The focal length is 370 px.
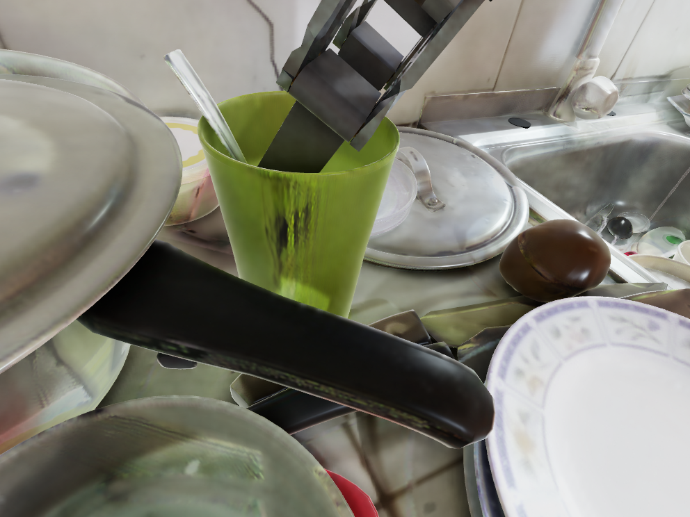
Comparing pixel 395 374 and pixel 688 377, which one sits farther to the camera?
pixel 688 377

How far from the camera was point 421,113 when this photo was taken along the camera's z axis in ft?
1.581

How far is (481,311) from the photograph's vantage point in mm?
266

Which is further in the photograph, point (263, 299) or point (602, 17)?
point (602, 17)

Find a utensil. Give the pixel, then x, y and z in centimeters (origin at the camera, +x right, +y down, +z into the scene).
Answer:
(177, 63), at (-6.9, -8.0, 15.4)

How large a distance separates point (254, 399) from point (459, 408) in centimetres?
11.5

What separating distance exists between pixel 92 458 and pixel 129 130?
0.452 ft

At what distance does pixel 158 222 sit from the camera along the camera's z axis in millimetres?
123

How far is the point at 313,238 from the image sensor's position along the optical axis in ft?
0.538

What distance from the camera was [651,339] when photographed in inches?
8.41

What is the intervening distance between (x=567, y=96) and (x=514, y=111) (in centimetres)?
7.7

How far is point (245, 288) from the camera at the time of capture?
0.131 m

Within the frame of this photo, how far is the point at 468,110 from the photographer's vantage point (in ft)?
1.677

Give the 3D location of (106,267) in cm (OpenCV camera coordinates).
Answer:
(-6.9, 0.3, 10.8)

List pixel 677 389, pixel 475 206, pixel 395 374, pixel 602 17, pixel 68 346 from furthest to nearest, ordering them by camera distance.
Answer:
pixel 602 17 > pixel 475 206 > pixel 677 389 > pixel 68 346 > pixel 395 374

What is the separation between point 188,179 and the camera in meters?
0.282

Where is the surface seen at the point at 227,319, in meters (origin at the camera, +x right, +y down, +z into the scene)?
(-0.038, 0.020, 0.121)

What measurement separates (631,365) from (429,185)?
20.4 centimetres
